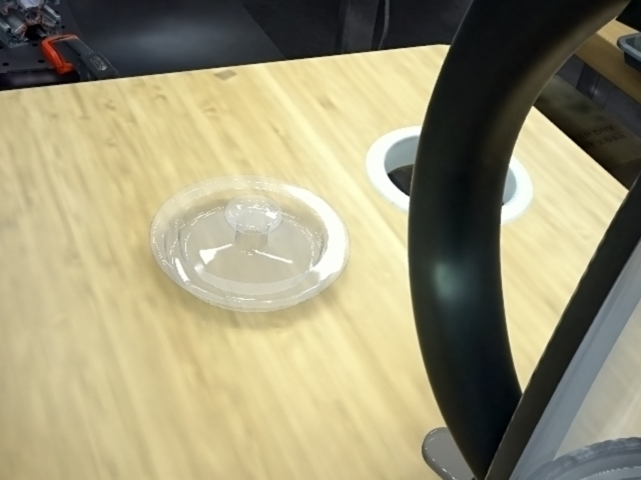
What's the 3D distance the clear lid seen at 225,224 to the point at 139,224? 42 mm.
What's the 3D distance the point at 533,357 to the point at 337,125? 193 mm.
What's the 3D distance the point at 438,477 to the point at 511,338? 86 mm.
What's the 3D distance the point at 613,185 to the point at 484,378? 259 mm.
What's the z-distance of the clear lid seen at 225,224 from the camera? 395 mm.
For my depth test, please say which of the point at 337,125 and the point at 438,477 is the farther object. The point at 337,125.
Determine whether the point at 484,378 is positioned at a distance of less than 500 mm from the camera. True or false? True.
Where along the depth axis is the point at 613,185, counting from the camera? 474 mm.
